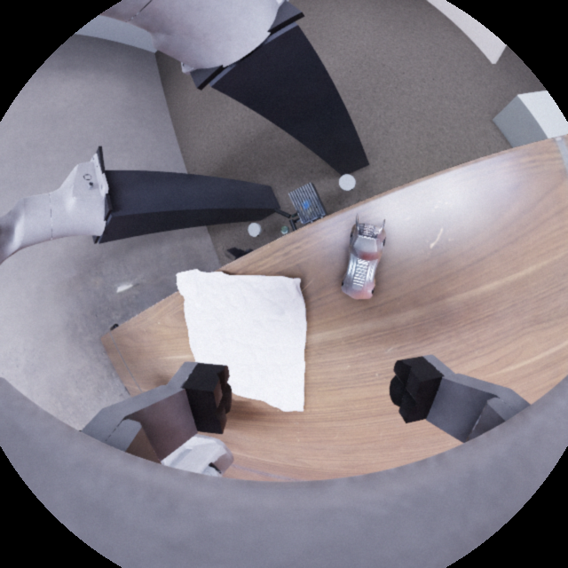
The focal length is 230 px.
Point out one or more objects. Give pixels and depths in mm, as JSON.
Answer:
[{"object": "white tissue", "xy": [248, 341], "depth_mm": 277}]

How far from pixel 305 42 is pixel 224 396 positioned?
0.36m

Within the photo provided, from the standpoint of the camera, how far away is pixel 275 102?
0.29 metres

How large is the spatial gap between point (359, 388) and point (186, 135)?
68.68 inches

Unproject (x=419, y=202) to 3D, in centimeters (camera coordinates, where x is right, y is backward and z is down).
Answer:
(11.5, -15.9, -6.9)

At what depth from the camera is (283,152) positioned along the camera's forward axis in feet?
3.38

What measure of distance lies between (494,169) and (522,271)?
9.5cm

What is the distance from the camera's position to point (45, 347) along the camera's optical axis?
479 mm

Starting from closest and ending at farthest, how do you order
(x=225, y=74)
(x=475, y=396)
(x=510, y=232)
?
1. (x=475, y=396)
2. (x=510, y=232)
3. (x=225, y=74)

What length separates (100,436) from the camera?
2.8 centimetres

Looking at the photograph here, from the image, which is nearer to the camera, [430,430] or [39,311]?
[430,430]

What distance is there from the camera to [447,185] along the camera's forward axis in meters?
0.14

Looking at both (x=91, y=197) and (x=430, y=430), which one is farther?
(x=91, y=197)

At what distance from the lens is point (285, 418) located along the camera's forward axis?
12.01 inches

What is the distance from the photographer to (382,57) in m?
0.64

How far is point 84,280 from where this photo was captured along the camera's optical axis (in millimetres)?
691

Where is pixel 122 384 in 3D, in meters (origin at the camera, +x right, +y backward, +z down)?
(-0.684, -0.712, 0.425)

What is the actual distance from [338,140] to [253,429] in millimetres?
729
